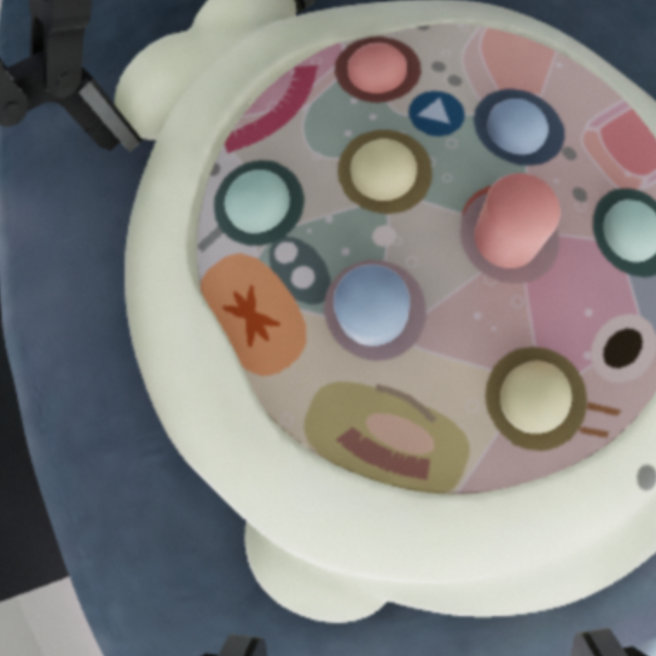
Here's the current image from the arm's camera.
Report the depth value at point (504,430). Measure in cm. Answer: approximately 11.8 cm
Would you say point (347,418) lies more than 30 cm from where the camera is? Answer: no
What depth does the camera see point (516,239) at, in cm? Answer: approximately 10.7 cm
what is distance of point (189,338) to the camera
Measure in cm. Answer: approximately 13.1 cm
